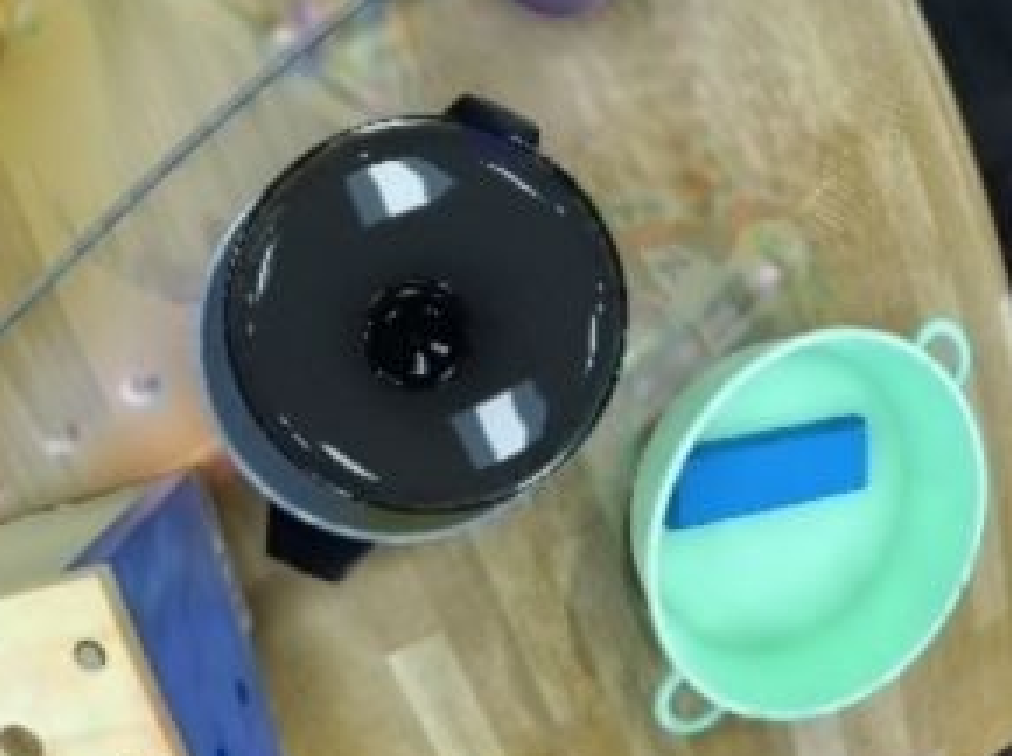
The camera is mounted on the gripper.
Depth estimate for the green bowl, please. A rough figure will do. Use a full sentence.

From where the picture was taken, the green bowl is about 32 cm away.

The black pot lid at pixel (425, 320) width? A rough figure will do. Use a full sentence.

The estimated width of the black pot lid at pixel (425, 320) is 12 cm.

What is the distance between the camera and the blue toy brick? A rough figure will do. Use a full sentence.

Relative to the camera, the blue toy brick sits at a depth of 29 cm.

